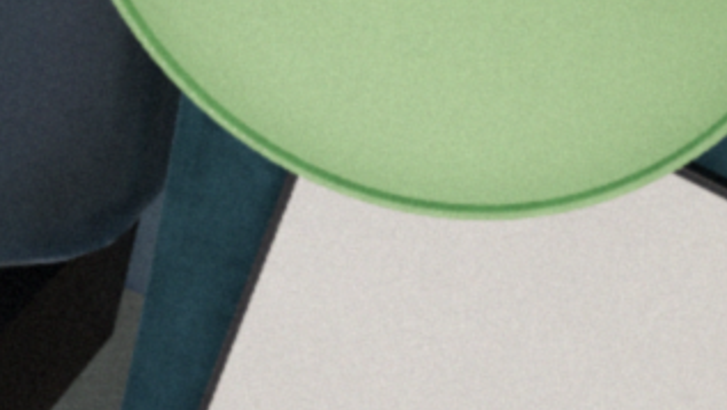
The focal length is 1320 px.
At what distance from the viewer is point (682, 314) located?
13.58 inches

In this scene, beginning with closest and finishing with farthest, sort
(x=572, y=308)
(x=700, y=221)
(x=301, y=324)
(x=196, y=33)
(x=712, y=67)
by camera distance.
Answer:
(x=712, y=67), (x=196, y=33), (x=700, y=221), (x=572, y=308), (x=301, y=324)

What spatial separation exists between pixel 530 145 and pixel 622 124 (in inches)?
0.59

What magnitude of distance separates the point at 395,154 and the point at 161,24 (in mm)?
43

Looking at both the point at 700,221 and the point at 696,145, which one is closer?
the point at 696,145

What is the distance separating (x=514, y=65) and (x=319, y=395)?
0.218m

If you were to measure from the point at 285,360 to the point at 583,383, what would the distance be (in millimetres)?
90

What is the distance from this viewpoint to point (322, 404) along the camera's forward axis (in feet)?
1.315

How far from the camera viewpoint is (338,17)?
205 millimetres

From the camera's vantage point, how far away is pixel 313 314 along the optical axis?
15.13 inches

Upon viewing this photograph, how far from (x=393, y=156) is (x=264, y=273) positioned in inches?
6.83

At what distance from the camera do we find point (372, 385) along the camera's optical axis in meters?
0.391

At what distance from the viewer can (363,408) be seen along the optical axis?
1.301 ft

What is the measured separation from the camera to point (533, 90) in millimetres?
200

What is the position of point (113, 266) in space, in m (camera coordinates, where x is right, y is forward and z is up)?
(-0.159, 0.853, -0.039)

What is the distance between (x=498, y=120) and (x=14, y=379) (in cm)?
60.4

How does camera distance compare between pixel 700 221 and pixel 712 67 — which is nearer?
pixel 712 67

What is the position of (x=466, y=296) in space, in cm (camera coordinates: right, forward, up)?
(2.8, 36.4, -2.5)

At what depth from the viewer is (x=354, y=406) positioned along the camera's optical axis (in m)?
0.397

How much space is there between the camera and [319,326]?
0.386m

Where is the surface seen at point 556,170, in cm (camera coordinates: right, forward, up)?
(3.0, 20.6, 0.5)

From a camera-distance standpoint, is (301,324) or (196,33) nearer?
(196,33)

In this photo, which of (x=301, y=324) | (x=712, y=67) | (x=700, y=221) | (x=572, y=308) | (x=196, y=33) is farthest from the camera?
(x=301, y=324)
